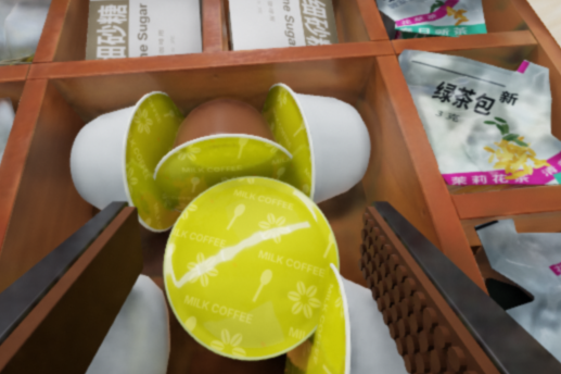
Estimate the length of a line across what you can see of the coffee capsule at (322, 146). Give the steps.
Actual size ≈ 4.0 cm
Endpoints: (305, 94), (339, 194)
Size in pixels = √((339 - 305)² + (194 - 94)²) = 106 px
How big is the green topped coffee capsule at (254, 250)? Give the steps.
Actual size ≈ 5.4 cm
Endpoints: (215, 353), (282, 181)
Size in pixels = √((282 - 215)² + (353 - 181)²) = 185 px
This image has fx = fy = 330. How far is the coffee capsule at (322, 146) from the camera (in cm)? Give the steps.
Distance = focal length × actual size / size in pixels = 330 × 4.0 / 106 = 12.5 cm
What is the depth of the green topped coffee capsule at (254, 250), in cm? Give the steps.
Distance = focal length × actual size / size in pixels = 330 × 5.4 / 185 = 9.6 cm
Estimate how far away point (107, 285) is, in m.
0.075
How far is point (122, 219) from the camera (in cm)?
8.5
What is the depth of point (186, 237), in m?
0.104
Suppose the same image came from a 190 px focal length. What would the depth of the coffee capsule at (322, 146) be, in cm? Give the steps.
Distance = focal length × actual size / size in pixels = 190 × 4.0 / 106 = 7.2 cm
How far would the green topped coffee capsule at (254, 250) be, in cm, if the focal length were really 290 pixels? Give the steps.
Distance = focal length × actual size / size in pixels = 290 × 5.4 / 185 = 8.5 cm
